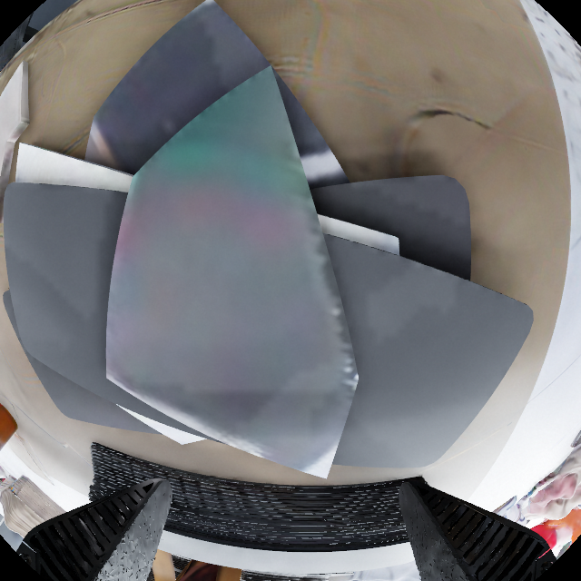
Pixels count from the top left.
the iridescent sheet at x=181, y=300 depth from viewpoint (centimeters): 9
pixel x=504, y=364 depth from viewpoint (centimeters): 9
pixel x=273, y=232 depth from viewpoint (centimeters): 8
